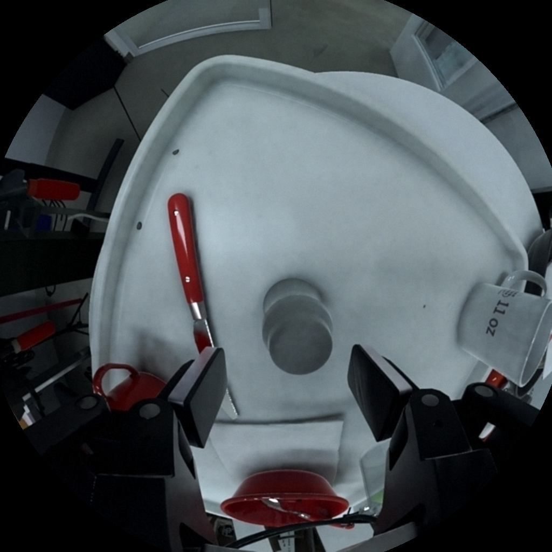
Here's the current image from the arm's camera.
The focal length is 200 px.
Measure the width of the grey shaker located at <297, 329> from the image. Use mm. About 36 millimetres
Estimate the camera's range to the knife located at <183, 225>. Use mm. About 135 millimetres
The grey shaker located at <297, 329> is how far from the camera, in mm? About 81 millimetres
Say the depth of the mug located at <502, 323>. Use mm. About 93 millimetres
